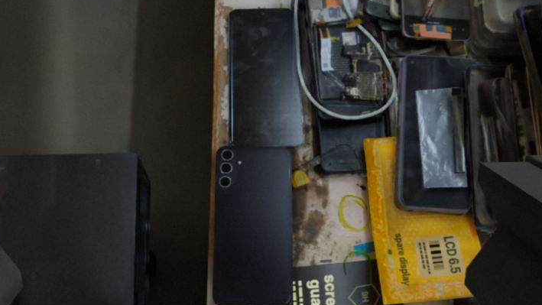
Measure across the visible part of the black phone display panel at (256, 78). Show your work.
True size ≈ 7.1 cm
Opposite edges: (228, 78), (299, 78)
Size in pixels = 299 - 228 = 71 px
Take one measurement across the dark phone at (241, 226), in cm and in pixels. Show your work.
True size ≈ 7.3 cm
Opposite edges: (214, 226), (291, 226)
Size in pixels = 291 - 214 = 77 px
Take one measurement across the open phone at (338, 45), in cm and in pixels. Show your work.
True size ≈ 6.1 cm
Opposite edges: (311, 50), (372, 41)
Size in pixels = √((372 - 311)² + (50 - 41)²) = 62 px
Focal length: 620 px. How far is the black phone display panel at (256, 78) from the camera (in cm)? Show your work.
Distance = focal length · true size / size in pixels = 620 · 7.1 / 71 = 62.0 cm
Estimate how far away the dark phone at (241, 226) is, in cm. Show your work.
Distance = focal length · true size / size in pixels = 620 · 7.3 / 77 = 58.8 cm
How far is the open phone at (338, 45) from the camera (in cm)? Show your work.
Distance = focal length · true size / size in pixels = 620 · 6.1 / 62 = 61.0 cm
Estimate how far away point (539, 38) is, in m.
0.539
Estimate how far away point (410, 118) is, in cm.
58.4
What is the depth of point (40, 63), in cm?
145.5
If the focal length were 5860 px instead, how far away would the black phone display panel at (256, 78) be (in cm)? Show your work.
Distance = focal length · true size / size in pixels = 5860 · 7.1 / 71 = 586.0 cm
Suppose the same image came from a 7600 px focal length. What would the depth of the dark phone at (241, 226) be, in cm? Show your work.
Distance = focal length · true size / size in pixels = 7600 · 7.3 / 77 = 720.5 cm
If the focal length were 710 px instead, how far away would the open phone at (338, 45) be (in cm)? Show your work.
Distance = focal length · true size / size in pixels = 710 · 6.1 / 62 = 69.9 cm
